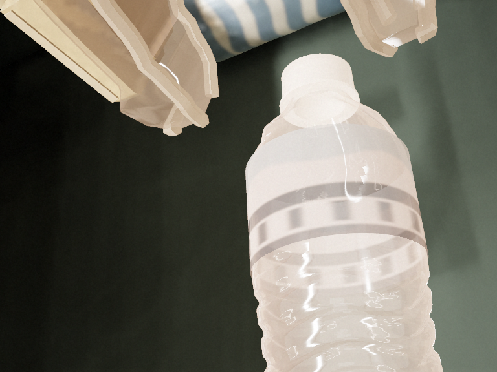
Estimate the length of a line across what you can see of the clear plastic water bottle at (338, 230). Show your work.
True size ≈ 5.8 cm
Edges: (249, 241), (421, 220)
Apparent size = √((421 − 249)² + (241 − 220)²) = 173 px
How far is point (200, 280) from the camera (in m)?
0.281
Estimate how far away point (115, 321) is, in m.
0.294
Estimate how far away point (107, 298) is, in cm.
30.3
